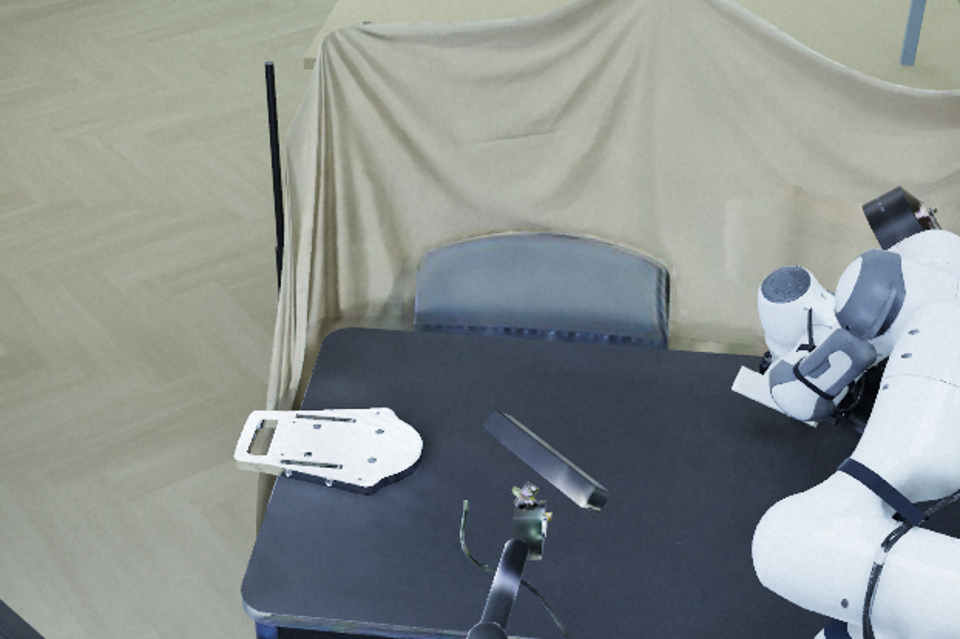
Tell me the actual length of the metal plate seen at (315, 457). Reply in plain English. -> About 1.0 feet, I think.
